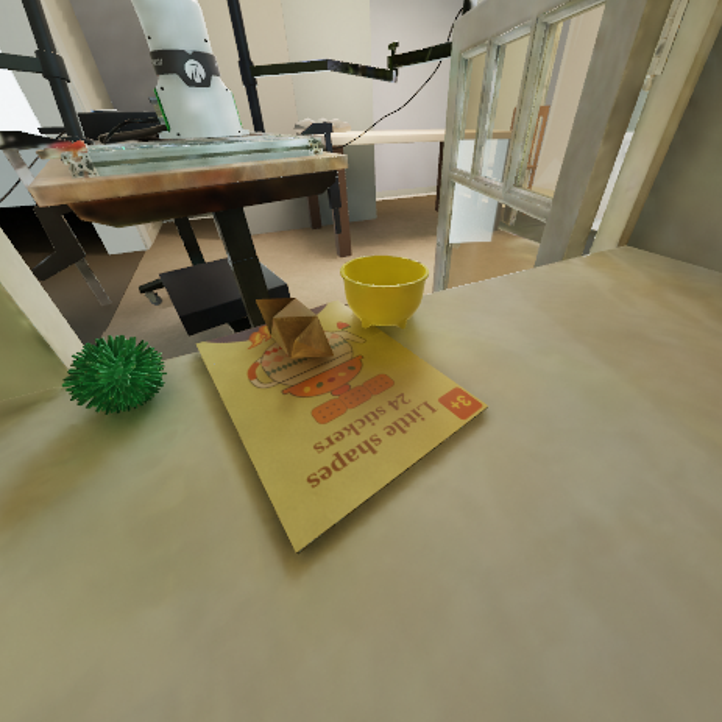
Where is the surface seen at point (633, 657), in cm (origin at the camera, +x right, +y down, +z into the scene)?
(7.6, 7.8, 8.4)

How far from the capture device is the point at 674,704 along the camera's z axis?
78 millimetres

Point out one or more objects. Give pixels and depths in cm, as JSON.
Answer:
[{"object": "yellow cup", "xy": [373, 295], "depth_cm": 18.7}, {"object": "green spiky ball", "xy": [125, 381], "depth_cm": 16.3}, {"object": "paned door", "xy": [512, 209], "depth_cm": 45.3}, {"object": "small brown faceted ornament", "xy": [304, 336], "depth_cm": 17.6}, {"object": "colourful paper", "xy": [381, 423], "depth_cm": 14.9}]

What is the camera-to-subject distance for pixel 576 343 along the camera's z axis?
18.5 cm

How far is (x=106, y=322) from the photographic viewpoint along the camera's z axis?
5.558 ft

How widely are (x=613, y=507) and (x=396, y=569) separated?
84 mm

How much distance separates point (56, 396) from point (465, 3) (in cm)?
88.1

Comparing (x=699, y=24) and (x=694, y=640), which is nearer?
(x=694, y=640)

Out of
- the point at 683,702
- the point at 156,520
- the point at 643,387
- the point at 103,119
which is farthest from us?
the point at 103,119

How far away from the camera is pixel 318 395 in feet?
0.55

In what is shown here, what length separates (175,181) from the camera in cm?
61.4

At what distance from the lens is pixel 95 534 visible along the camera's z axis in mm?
130

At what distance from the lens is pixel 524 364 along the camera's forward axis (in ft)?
0.58

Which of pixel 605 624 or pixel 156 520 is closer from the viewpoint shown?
pixel 605 624

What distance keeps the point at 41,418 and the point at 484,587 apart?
8.49 inches

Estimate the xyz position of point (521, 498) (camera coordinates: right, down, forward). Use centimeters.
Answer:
(6.5, 5.0, 11.9)

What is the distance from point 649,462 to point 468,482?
7.8 cm

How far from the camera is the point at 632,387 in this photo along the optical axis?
0.504 feet
